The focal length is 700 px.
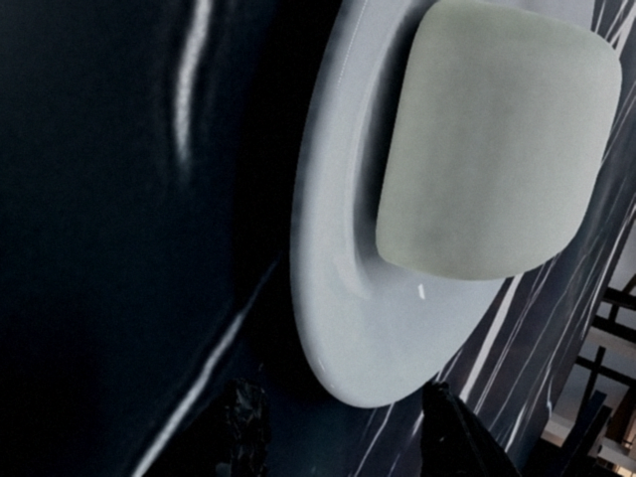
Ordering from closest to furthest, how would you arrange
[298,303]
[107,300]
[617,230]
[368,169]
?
[107,300] < [298,303] < [368,169] < [617,230]

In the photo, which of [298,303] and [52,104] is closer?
[52,104]

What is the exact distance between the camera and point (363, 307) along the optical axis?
6.77 inches

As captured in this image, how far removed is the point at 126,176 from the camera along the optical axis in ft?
0.354

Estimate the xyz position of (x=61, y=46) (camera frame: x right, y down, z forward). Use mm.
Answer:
(-34, -25, 91)

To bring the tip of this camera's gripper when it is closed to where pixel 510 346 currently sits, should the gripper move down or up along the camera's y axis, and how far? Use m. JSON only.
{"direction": "down", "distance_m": 0.028}

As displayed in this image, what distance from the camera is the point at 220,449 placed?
2.96 inches

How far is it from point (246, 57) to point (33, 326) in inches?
2.22

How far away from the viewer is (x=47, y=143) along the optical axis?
0.310ft

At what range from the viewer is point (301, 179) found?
0.125 metres

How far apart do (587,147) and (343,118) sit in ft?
0.219

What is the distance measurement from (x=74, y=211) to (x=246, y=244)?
0.043 metres

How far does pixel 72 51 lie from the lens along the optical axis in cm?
9.3

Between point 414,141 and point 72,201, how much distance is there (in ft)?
0.257

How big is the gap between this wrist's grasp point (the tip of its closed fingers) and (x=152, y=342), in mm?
43

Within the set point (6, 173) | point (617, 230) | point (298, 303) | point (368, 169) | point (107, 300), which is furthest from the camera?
point (617, 230)

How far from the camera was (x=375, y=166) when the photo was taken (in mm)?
164

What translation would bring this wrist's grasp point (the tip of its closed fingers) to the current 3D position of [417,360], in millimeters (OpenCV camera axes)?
(26, 10, 106)

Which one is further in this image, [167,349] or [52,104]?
[167,349]

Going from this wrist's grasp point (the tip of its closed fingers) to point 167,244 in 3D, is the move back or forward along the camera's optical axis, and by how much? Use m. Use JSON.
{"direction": "forward", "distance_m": 0.022}

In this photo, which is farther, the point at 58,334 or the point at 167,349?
the point at 167,349

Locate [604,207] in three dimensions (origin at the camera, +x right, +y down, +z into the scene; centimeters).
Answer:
(17.5, -1.9, 42.6)

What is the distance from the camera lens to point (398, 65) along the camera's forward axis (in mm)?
157

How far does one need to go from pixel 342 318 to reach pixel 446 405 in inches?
2.88

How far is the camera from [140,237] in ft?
0.376

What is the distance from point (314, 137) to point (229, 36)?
0.022 meters

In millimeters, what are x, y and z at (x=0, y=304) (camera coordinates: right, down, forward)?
(-44, 9, 97)
